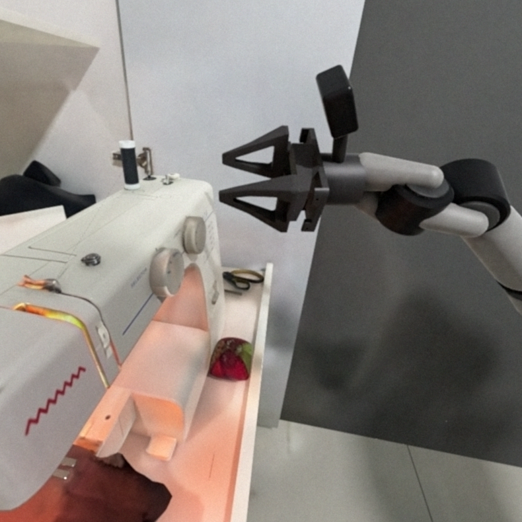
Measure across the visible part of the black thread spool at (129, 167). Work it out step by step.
Real size ≈ 5.8 cm
Endpoints: (126, 140), (132, 189)
Size in the image = √((132 − 126)² + (189 − 140)²) = 49 px
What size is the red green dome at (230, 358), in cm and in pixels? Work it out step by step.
Real size ≈ 6.4 cm
Endpoints: (211, 355), (252, 362)
Size in the image = √((252 − 211)² + (362 − 355)²) = 42 px
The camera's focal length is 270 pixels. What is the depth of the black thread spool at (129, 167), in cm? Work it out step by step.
Depth = focal length × real size ÷ size in the image = 270 × 5.8 ÷ 49 = 32.0 cm
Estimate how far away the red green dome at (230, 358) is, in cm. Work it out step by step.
Depth = focal length × real size ÷ size in the image = 270 × 6.4 ÷ 42 = 41.1 cm
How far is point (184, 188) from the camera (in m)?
0.364
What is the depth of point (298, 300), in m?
0.742
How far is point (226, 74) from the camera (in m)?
0.539
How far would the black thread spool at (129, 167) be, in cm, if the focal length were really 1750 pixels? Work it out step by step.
Depth = focal length × real size ÷ size in the image = 1750 × 5.8 ÷ 49 = 207.1 cm
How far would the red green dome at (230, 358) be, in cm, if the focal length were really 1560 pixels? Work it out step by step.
Depth = focal length × real size ÷ size in the image = 1560 × 6.4 ÷ 42 = 237.7 cm
